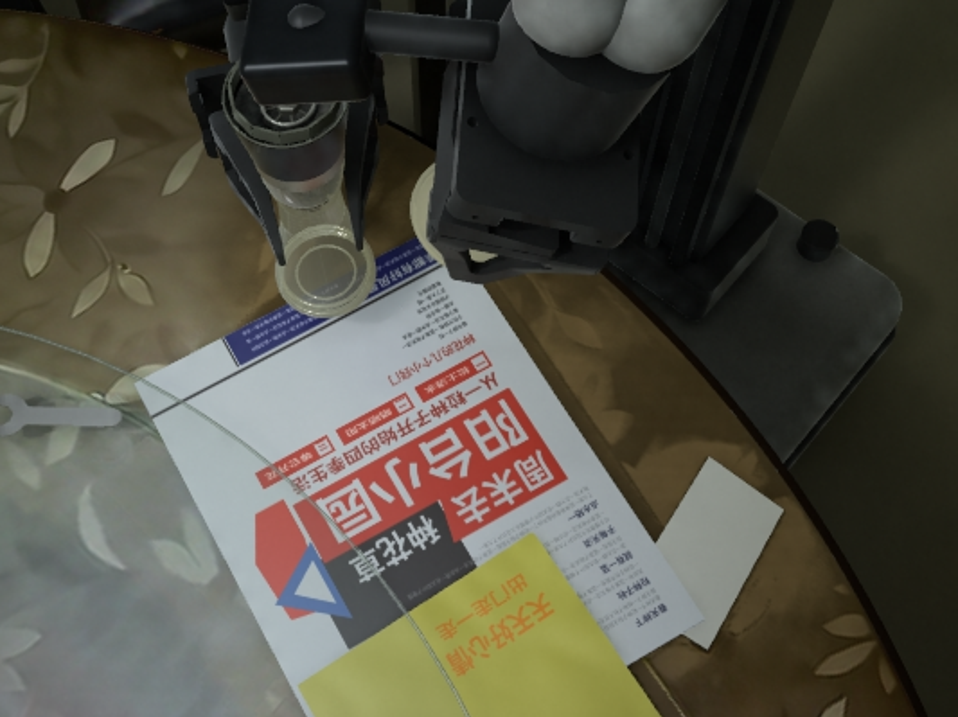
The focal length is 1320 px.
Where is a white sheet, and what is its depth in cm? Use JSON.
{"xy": [721, 514], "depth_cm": 73.8}
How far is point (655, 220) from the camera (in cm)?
131.1
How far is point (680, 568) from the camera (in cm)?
72.8
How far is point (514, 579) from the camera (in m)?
0.729
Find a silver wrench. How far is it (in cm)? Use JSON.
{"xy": [112, 417], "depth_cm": 75.3}
